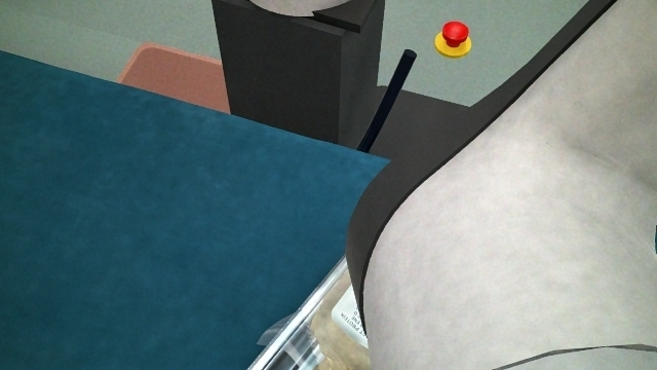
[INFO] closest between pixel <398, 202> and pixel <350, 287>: pixel <398, 202>
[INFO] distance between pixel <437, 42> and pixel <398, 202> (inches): 38.3
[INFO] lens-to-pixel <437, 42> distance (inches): 45.4
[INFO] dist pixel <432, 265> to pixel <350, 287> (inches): 9.5
